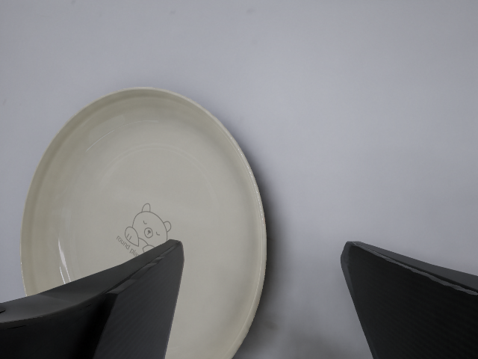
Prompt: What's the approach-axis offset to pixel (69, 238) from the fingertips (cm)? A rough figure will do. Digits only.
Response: 9

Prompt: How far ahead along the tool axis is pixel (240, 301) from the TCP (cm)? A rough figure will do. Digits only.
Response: 2

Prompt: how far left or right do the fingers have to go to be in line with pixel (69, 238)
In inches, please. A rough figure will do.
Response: left 6

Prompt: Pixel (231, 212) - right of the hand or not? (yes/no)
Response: no

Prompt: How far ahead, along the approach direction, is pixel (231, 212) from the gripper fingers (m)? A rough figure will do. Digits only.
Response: 0.07

